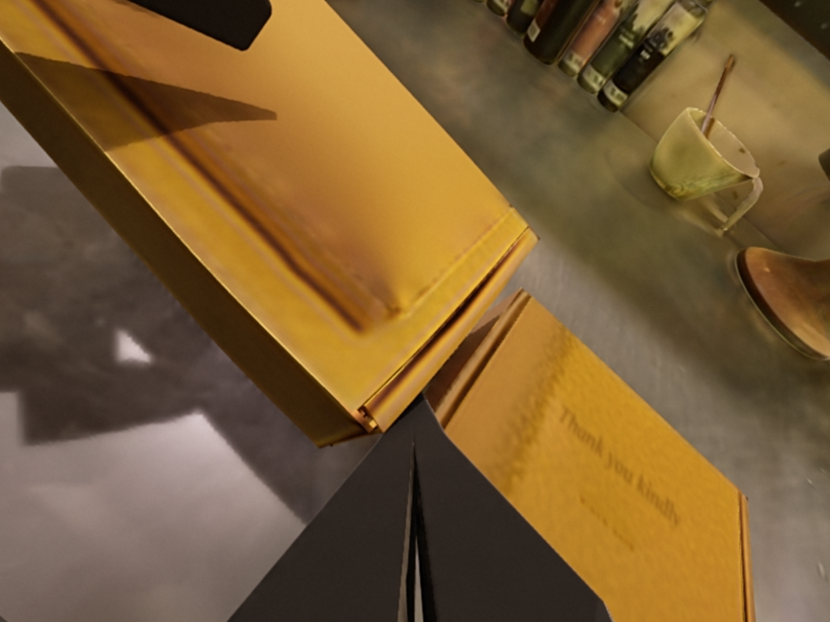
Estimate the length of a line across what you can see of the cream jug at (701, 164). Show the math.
Real size ≈ 14.7 cm
Endpoints: (665, 133), (751, 206)
Size in pixels = √((751 - 665)² + (206 - 133)²) = 113 px
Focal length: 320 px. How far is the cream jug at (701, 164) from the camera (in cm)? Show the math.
Distance from the camera = focal length × real size / size in pixels = 320 × 14.7 / 113 = 41.6 cm
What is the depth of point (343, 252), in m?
0.09
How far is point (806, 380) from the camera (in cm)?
36.9
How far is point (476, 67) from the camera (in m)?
0.40
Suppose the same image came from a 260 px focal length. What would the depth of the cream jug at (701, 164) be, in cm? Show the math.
Distance from the camera = focal length × real size / size in pixels = 260 × 14.7 / 113 = 33.8 cm
